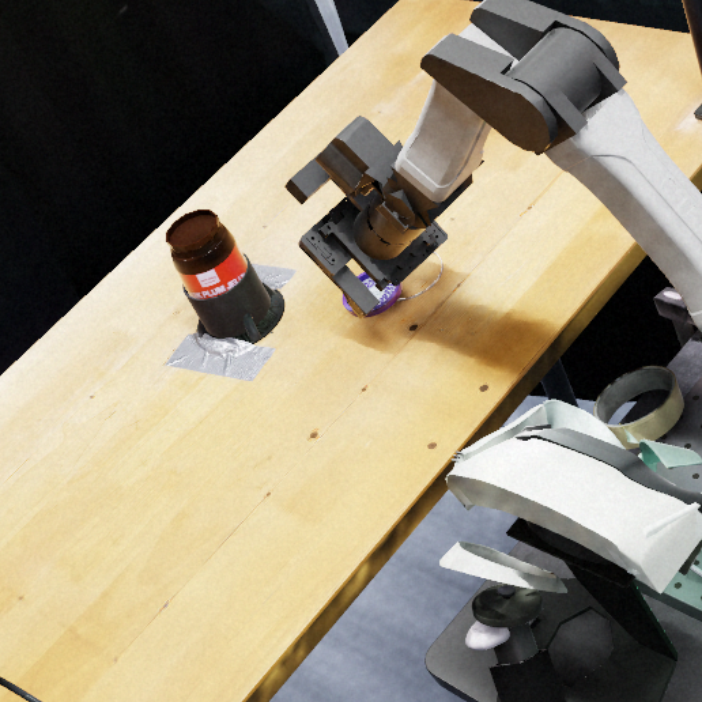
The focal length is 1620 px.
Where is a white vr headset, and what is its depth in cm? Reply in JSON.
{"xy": [606, 516], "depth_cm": 111.6}
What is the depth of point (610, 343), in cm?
249.7
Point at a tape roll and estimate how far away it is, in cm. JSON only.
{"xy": [656, 377], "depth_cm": 147.6}
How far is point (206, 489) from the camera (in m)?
1.591
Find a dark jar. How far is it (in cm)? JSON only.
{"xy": [214, 264], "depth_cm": 169.9}
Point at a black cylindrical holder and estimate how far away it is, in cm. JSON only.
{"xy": [240, 313], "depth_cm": 173.2}
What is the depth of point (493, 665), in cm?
127.0
